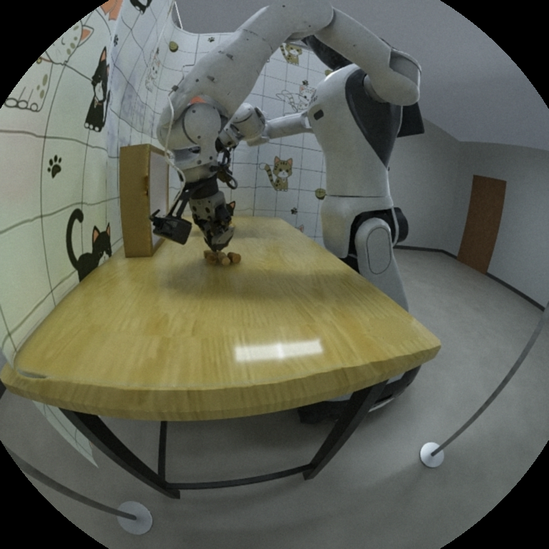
**Depth of pixel (x=109, y=314) from the viewer (mm)?**
256 mm

**Between pixel (x=278, y=224) and pixel (x=297, y=311), what's the distance (mm)?**
682 mm

**What depth does the camera see pixel (x=148, y=254) at (mm)?**
471 mm

**Estimate the camera's range to pixel (x=297, y=311). (Unit: mm)**
320 mm

**Is pixel (x=292, y=284) located more distant from the camera compared to pixel (x=278, y=224)? True or false?**
false

**Camera-to-pixel (x=131, y=332) range (mm)?**
233 mm

**dist pixel (x=292, y=284) to pixel (x=109, y=314) (mm)?**
312 mm

